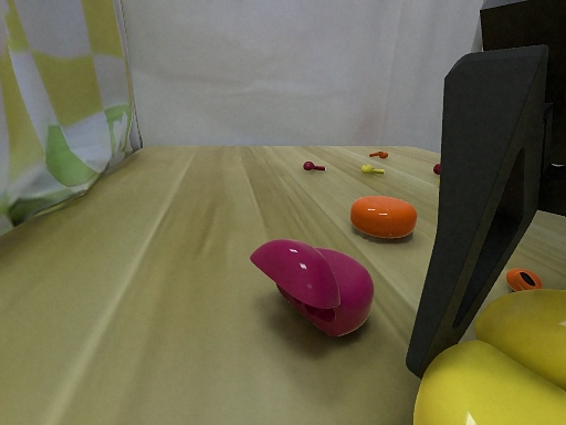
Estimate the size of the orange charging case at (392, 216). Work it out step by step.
Real size ≈ 4.7 cm
Edges: (350, 216), (416, 216)
Apparent size = 416 − 350 = 66 px
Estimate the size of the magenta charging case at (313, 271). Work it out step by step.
Real size ≈ 4.8 cm
Edges: (281, 239), (364, 321)
Apparent size = √((364 − 281)² + (321 − 239)²) = 117 px
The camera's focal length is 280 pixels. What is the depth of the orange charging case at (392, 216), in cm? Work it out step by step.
Depth = focal length × real size ÷ apparent size = 280 × 4.7 ÷ 66 = 19.9 cm
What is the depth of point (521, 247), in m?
0.205
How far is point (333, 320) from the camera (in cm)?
11.5
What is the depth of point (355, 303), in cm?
11.1
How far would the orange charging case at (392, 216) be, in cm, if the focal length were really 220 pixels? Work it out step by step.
Depth = focal length × real size ÷ apparent size = 220 × 4.7 ÷ 66 = 15.7 cm
